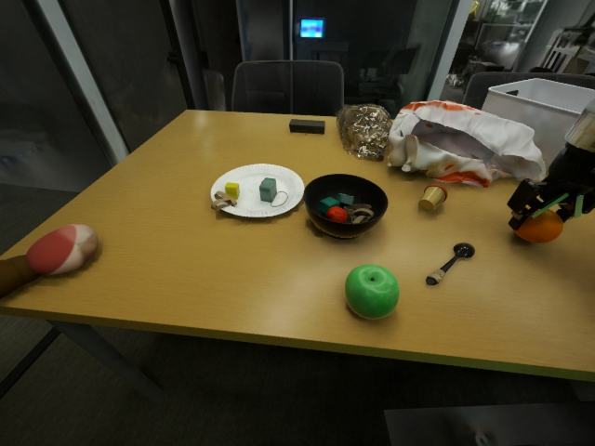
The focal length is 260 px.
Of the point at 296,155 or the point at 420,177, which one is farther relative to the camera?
the point at 296,155

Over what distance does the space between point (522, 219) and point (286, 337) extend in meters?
0.49

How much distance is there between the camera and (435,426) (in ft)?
1.36

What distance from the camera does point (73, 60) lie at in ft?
3.84

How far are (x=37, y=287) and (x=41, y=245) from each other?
7.2 cm

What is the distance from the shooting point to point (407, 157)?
2.182 feet

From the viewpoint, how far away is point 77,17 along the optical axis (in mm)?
1176

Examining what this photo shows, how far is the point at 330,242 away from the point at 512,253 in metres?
0.35

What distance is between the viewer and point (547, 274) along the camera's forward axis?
0.47 metres

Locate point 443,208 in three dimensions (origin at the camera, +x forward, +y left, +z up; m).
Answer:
(0.606, -0.344, 0.034)

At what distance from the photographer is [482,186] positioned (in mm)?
671

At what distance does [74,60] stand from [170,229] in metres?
1.23

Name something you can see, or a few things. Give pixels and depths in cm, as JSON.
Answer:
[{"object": "clear plastic bag", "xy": [355, 130], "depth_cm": 78.1}, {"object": "black bowl", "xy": [361, 190], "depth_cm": 58.8}, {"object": "orange", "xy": [551, 222], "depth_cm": 47.1}, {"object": "green apple", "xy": [379, 289], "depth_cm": 36.0}]

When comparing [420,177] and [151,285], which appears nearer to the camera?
[151,285]

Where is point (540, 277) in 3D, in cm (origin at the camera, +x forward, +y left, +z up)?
(46.1, -43.4, -9.7)

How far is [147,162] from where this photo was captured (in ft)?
2.49

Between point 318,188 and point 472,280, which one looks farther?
point 318,188

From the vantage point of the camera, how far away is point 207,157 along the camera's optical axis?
78.2 cm
